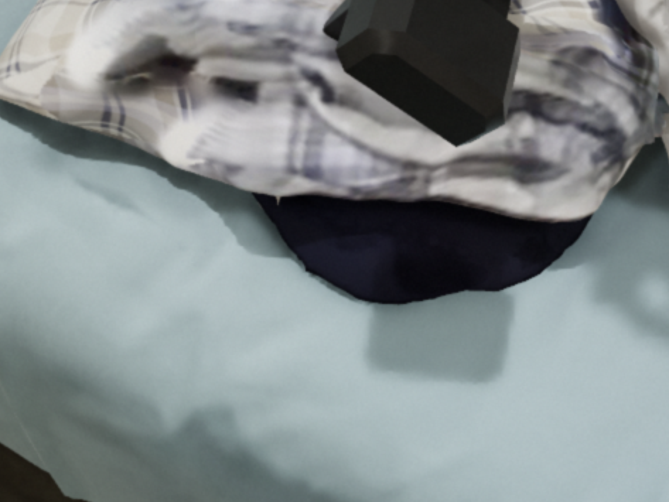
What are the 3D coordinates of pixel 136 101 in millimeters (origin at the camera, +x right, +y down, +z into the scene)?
(-87, -66, 587)

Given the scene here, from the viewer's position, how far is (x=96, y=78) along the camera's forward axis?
1.903 ft

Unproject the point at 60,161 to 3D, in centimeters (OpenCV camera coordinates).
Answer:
(-12.6, -4.1, 61.8)

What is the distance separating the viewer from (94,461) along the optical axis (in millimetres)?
721

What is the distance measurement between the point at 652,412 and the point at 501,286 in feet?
0.286

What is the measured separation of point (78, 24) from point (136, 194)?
0.269 feet

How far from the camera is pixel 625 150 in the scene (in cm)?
55.9

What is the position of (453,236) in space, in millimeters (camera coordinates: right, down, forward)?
(53, -6, 589)

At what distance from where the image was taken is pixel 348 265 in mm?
593

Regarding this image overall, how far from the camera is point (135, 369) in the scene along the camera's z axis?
0.614 m

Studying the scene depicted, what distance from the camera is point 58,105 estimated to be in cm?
59.3

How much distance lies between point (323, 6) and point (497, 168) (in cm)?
10.0

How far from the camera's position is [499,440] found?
0.579 meters

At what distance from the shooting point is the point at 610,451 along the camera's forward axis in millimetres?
574

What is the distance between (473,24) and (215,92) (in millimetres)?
168

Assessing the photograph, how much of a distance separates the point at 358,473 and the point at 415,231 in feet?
0.369

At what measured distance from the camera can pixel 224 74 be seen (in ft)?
1.880

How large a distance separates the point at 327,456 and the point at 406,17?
24.6 cm
